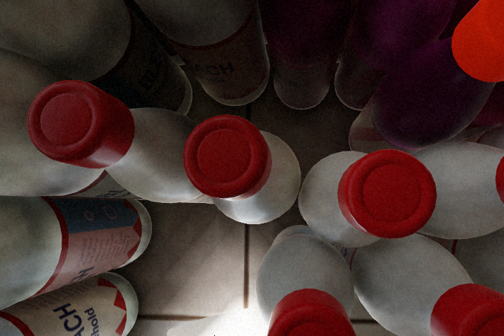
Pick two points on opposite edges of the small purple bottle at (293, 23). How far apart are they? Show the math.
True size ≈ 5.0 cm
Edge pixels: (263, 23), (348, 25)
Size in the image = √((348 − 263)² + (25 − 23)²) = 85 px
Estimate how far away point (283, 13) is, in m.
0.137
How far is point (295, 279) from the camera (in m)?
0.109
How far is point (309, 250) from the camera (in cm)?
12.9
